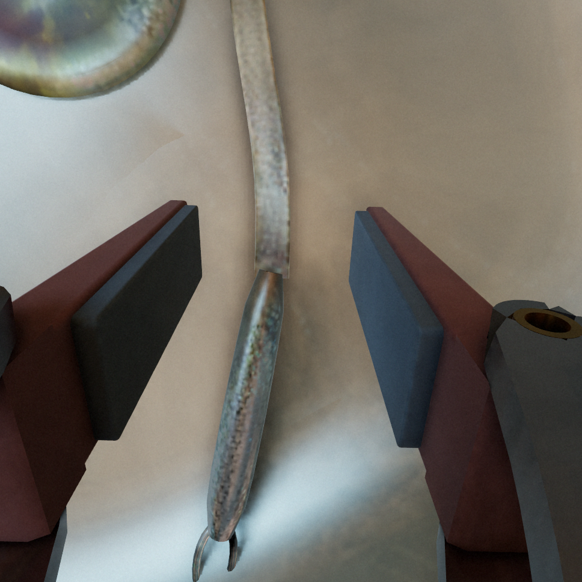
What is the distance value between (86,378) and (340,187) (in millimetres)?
121

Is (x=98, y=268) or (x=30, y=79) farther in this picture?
(x=30, y=79)

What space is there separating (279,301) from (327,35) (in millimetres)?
94

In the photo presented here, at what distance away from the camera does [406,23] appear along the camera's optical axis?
147mm

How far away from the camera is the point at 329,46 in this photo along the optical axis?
0.479ft

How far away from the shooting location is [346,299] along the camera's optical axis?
163mm

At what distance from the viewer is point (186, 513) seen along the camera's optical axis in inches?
6.50

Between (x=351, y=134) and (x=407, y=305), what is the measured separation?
0.113 meters

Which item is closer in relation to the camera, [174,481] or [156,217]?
[156,217]

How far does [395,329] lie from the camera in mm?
62

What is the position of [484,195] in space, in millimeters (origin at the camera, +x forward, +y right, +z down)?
(161, 74, -37)

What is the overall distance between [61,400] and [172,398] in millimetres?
119

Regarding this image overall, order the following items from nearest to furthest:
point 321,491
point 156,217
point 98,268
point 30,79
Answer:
point 98,268 → point 156,217 → point 30,79 → point 321,491

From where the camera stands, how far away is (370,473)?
15.9 centimetres

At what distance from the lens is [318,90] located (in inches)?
5.85

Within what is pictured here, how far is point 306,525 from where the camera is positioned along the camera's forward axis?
15.5 cm

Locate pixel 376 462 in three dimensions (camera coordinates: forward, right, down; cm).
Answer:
(16.0, 3.2, 6.5)
